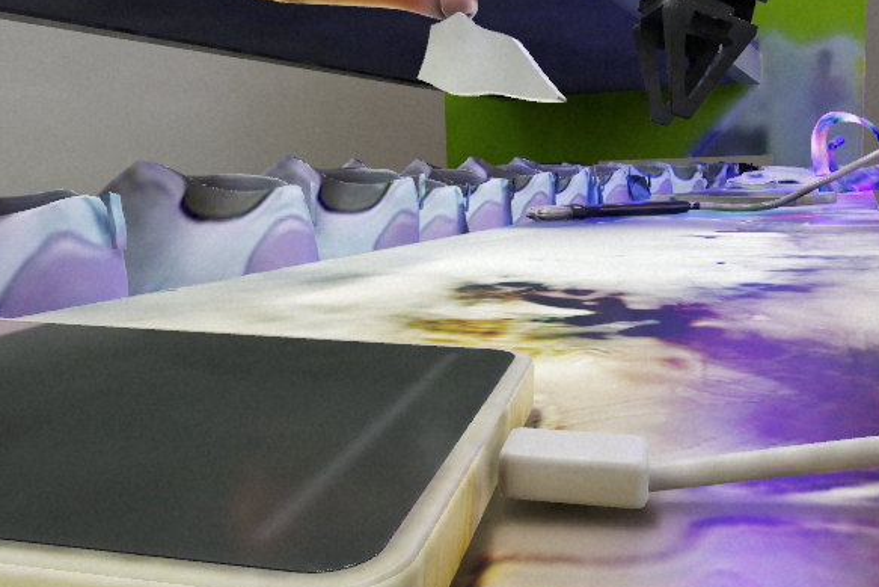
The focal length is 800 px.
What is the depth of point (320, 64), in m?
1.62
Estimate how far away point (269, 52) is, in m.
1.46
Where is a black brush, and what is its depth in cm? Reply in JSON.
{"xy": [551, 210], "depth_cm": 58.1}
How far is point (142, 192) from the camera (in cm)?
44.7
